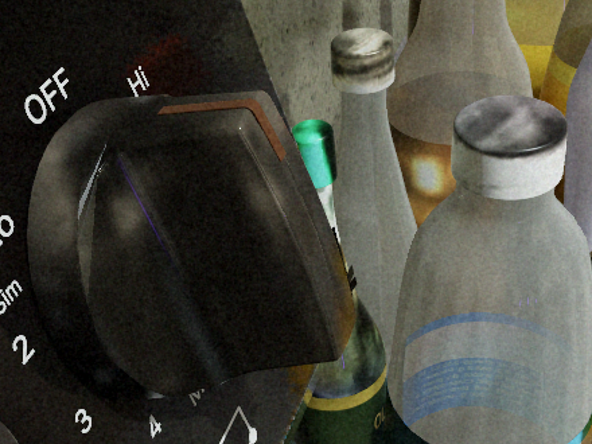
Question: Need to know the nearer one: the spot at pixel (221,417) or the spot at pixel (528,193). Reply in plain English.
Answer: Of the spot at pixel (221,417) and the spot at pixel (528,193), the one in front from the camera's view is the spot at pixel (221,417).

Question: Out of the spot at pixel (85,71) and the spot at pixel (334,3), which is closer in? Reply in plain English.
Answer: Between the spot at pixel (85,71) and the spot at pixel (334,3), the one more in the foreground is the spot at pixel (85,71).

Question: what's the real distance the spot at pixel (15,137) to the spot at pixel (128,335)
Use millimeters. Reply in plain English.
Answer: A string stretched from the spot at pixel (15,137) to the spot at pixel (128,335) would measure 35 millimetres.

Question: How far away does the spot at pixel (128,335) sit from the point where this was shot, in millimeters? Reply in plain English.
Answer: The spot at pixel (128,335) has a depth from the camera of 135 millimetres.

